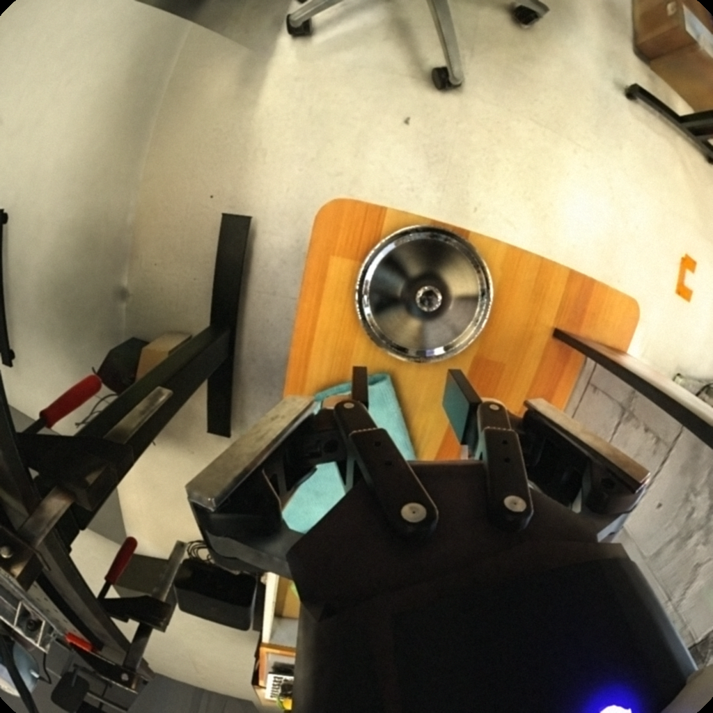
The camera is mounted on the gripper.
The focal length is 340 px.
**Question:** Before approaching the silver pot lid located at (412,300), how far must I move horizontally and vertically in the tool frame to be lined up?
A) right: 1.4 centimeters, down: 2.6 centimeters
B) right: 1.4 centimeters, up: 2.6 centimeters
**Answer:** B

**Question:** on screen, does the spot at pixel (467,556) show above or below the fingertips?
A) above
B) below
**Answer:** B

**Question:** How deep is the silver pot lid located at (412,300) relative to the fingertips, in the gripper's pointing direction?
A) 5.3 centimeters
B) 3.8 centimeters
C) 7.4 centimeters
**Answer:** C

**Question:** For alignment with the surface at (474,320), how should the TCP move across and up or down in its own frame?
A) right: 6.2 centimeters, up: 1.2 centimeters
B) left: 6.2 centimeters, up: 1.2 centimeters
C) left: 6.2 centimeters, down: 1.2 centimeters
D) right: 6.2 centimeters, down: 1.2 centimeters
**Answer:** A

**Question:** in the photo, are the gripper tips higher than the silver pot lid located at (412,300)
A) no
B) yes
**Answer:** A

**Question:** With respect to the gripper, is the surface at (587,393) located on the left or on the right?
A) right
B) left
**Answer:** A

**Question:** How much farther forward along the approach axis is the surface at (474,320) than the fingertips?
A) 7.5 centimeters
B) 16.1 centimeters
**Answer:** A

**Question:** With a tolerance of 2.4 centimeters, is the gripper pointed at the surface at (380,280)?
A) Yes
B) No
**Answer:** B

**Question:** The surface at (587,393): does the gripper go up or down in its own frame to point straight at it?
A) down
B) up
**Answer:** A

